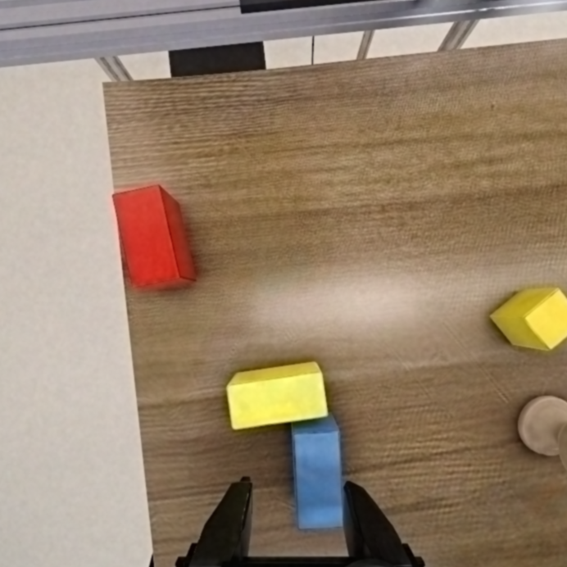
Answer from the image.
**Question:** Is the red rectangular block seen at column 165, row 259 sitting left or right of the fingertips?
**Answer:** left

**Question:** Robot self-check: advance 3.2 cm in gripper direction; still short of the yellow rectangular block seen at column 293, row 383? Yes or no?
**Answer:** no

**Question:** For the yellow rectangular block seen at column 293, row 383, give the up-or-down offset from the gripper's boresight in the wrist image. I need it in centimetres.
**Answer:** up: 5.9 cm

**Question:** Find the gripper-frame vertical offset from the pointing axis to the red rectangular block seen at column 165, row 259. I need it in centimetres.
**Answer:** up: 13.7 cm

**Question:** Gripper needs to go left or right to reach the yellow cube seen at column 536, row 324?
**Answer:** right

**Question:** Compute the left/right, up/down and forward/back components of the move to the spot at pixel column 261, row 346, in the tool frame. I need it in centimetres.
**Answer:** left: 2.4 cm, up: 7.8 cm, forward: 4.6 cm

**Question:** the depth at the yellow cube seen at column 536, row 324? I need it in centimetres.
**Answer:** about 16.9 cm

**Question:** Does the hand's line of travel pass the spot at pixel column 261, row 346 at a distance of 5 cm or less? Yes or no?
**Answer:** no

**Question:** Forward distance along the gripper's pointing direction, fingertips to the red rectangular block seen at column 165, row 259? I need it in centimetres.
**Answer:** about 1.4 cm

